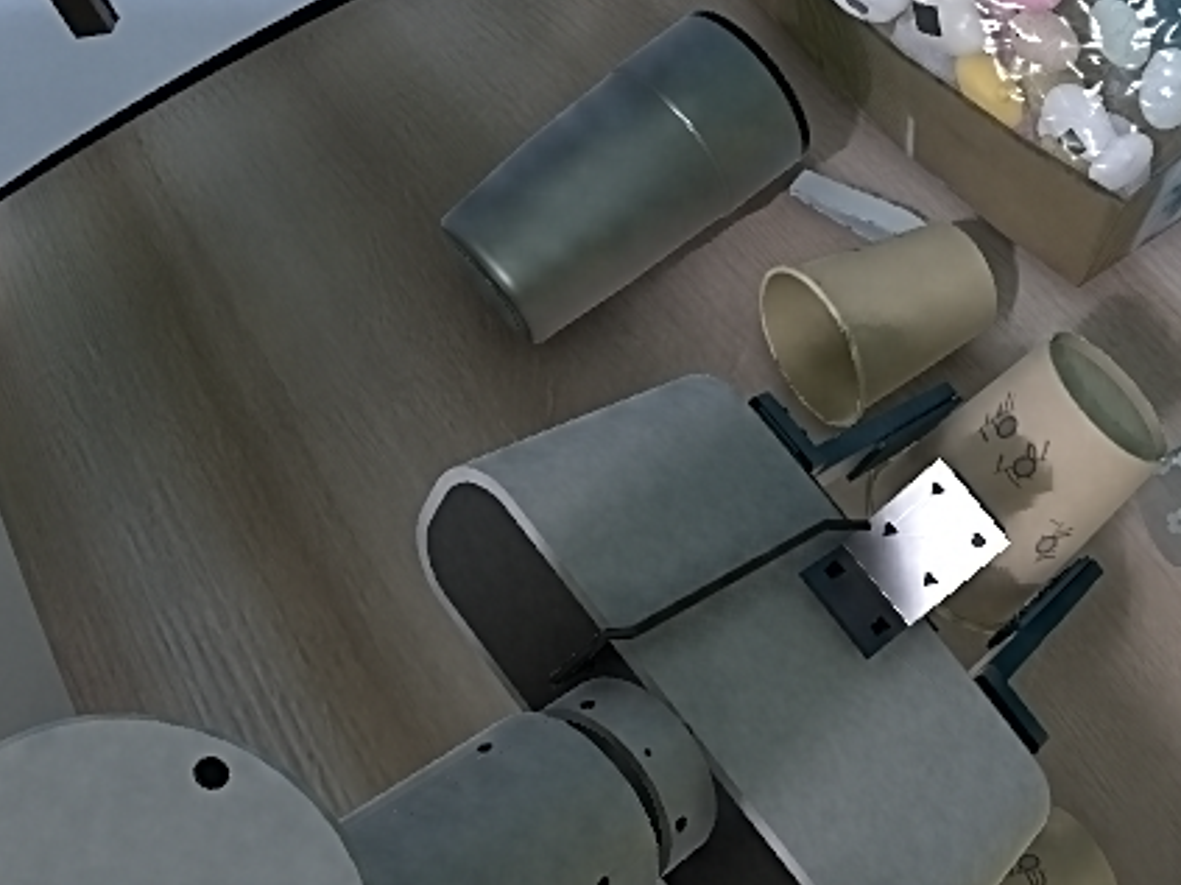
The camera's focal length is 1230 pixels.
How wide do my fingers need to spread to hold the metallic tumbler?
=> 7.9 centimeters
